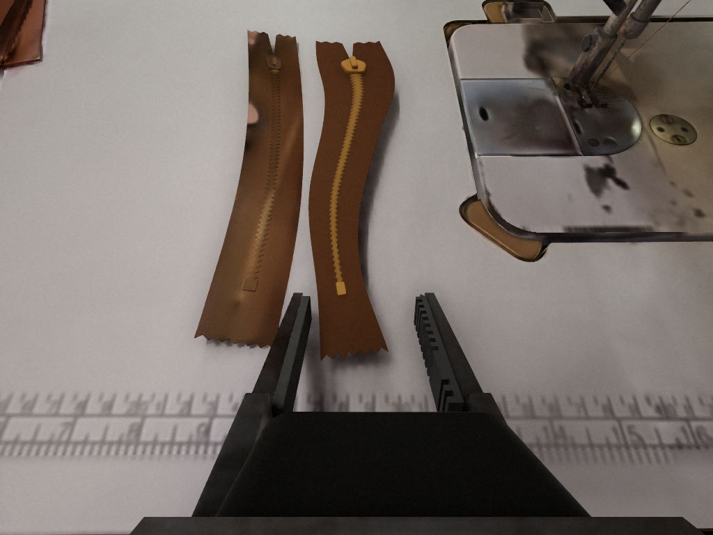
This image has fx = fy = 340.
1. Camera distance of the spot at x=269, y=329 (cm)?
approx. 14cm
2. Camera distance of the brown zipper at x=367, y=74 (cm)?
approx. 20cm
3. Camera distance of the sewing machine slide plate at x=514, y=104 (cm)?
approx. 20cm
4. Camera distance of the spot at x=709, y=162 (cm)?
approx. 18cm
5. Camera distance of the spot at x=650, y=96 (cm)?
approx. 21cm
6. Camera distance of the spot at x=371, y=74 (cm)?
approx. 20cm
